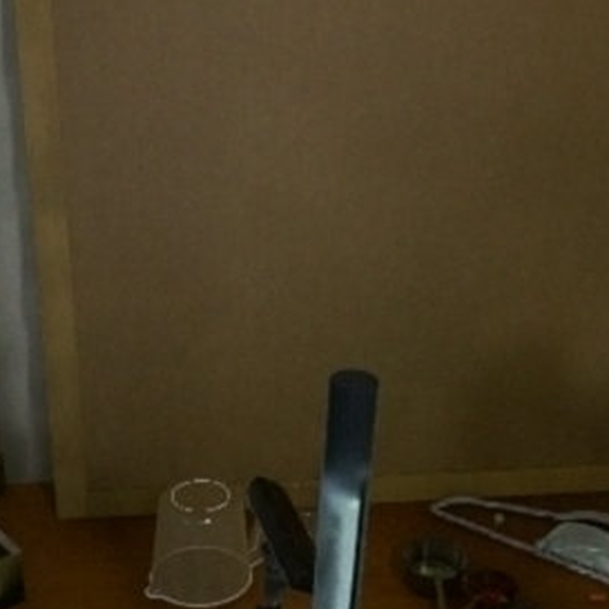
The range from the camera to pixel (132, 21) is 138 centimeters.
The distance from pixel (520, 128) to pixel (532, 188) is 8 centimeters.
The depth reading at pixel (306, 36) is 141 centimeters.
